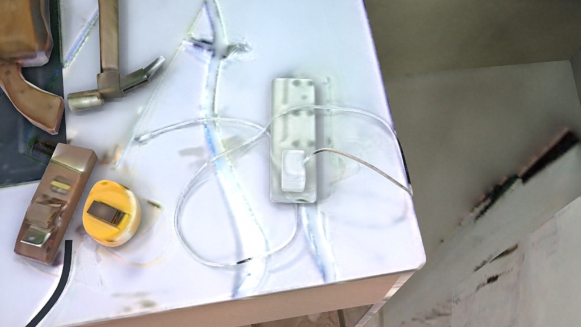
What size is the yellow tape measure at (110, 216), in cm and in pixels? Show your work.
True size: about 6.7 cm
Edges: (100, 243), (123, 185)
Apparent size = sqrt((123 - 100)^2 + (243 - 185)^2) = 62 px
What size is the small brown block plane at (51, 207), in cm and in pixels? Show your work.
True size: about 13.2 cm
Edges: (29, 259), (78, 146)
Apparent size = sqrt((78 - 29)^2 + (259 - 146)^2) = 123 px
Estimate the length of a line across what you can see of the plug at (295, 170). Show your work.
True size: about 2.5 cm
Edges: (282, 170), (305, 170)
Apparent size = 305 - 282 = 23 px
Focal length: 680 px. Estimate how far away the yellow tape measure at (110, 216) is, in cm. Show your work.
Distance = focal length * true size / apparent size = 680 * 6.7 / 62 = 73.5 cm
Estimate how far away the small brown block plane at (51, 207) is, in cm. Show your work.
Distance = focal length * true size / apparent size = 680 * 13.2 / 123 = 73.0 cm
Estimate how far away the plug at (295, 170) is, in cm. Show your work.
Distance = focal length * true size / apparent size = 680 * 2.5 / 23 = 73.9 cm
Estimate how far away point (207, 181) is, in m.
0.768
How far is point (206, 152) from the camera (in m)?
0.780
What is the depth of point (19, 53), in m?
0.788
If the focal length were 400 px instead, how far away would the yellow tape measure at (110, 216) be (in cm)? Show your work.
Distance = focal length * true size / apparent size = 400 * 6.7 / 62 = 43.2 cm
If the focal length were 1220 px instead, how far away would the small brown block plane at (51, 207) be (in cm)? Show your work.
Distance = focal length * true size / apparent size = 1220 * 13.2 / 123 = 130.9 cm
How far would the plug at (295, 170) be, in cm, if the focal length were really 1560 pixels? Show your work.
Distance = focal length * true size / apparent size = 1560 * 2.5 / 23 = 169.6 cm
